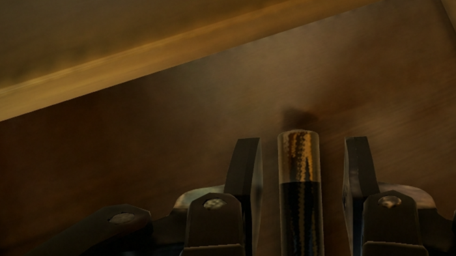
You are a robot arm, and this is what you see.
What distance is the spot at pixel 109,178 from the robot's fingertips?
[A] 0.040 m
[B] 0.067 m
[B]
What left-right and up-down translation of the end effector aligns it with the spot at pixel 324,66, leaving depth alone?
0.008 m right, 0.018 m up
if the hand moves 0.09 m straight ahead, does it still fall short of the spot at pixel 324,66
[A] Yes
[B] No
[B]
